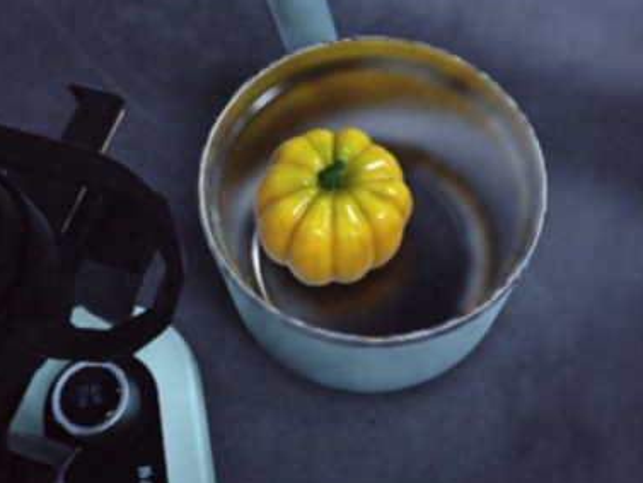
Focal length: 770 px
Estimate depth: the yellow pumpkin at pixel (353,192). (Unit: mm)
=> ~382 mm.
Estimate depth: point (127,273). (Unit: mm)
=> ~274 mm.
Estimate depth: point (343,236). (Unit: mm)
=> ~375 mm.
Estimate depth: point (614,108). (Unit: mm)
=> ~467 mm.
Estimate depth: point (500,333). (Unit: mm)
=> ~410 mm.
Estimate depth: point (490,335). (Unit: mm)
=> ~410 mm.
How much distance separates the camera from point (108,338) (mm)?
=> ~202 mm.
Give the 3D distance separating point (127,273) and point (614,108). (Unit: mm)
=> ~327 mm.
